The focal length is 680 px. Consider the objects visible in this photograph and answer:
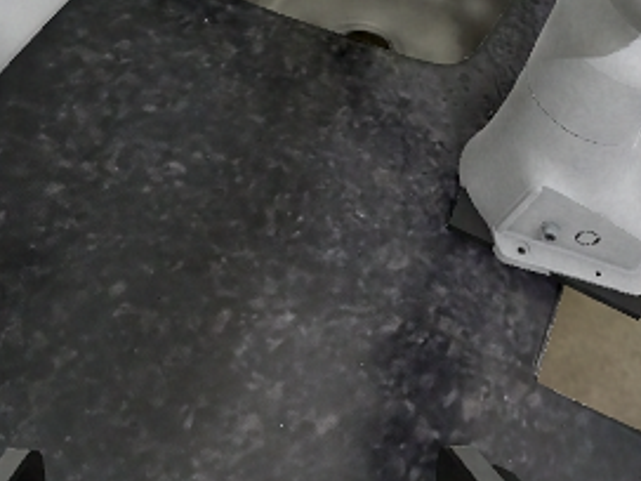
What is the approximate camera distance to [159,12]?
2.311ft

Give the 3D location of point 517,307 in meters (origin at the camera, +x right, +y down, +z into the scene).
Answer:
(0.173, 0.058, 0.584)

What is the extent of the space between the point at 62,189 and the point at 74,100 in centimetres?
10.6

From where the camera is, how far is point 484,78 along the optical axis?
712 mm

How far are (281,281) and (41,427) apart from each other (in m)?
0.23

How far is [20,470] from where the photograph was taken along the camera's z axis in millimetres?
118

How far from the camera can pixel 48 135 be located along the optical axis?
611 millimetres

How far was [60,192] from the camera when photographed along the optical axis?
22.95 inches

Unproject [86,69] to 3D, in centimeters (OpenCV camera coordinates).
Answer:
(-23.7, -17.6, 65.5)

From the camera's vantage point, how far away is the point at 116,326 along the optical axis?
0.53 m

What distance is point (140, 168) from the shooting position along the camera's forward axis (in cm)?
60.5

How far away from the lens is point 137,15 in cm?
70.0

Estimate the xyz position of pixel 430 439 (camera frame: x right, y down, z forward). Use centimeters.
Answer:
(8.7, 15.5, 51.8)

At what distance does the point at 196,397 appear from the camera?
51.2cm
